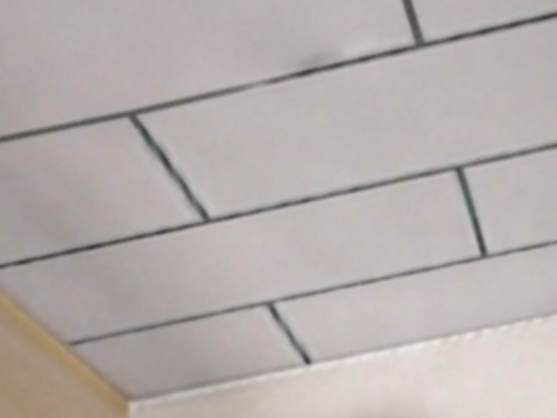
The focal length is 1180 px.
Give me the range from the camera to the surface at [334, 5].

Around 181 mm.

Please identify which of the surface at [145, 67] and the surface at [83, 197] is nearest the camera.

The surface at [145, 67].

Is the gap between the camera and the surface at [235, 287] smaller than 500 mm?

Yes.

How distant is the surface at [145, 67] from the surface at [301, 246]?

Around 64 mm.

how far away is the surface at [101, 405] from the surface at [334, 5]

Around 138 mm.

What's the range from the camera to the surface at [101, 405]?

Around 284 mm.

